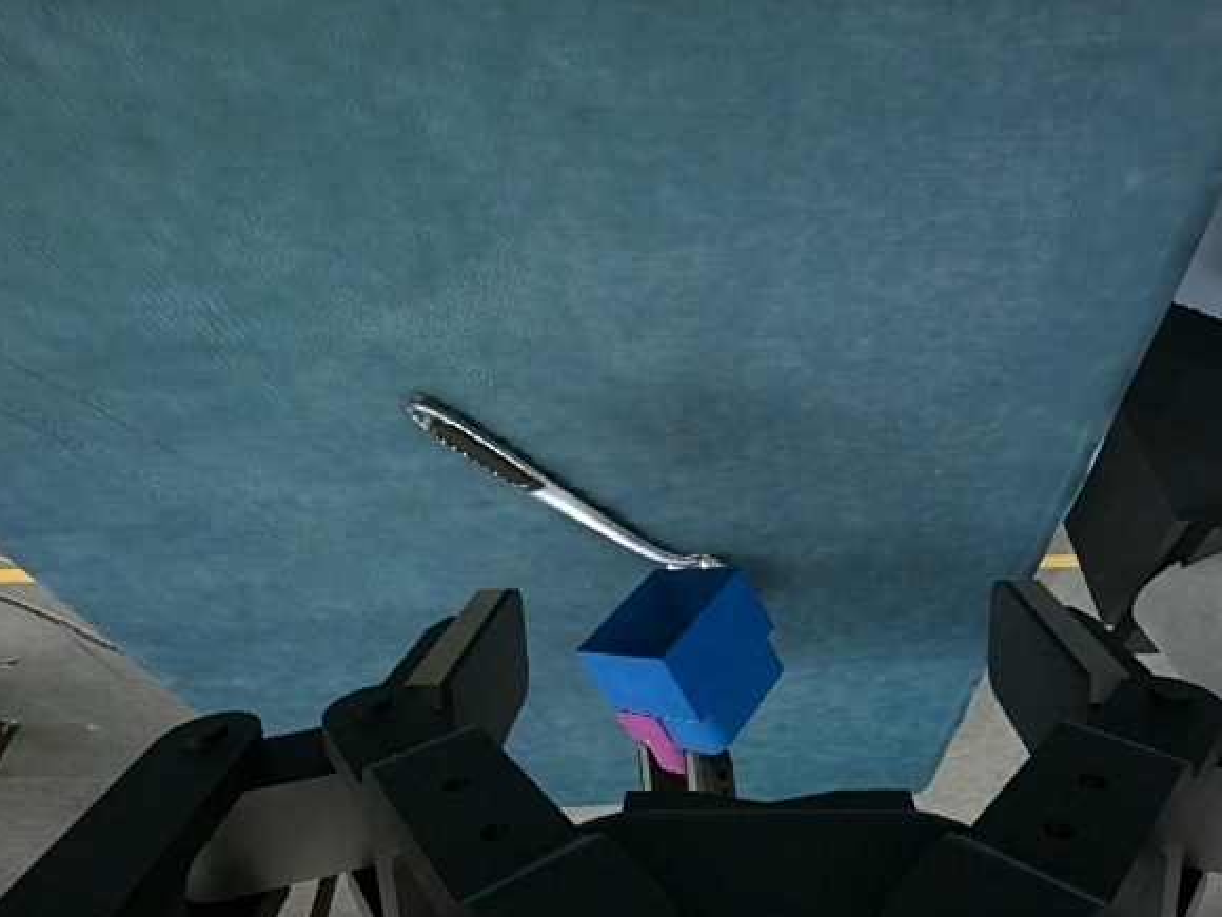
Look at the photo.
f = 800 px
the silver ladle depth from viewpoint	17.6 inches
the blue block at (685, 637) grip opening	3.3 inches
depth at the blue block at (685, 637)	13.4 inches
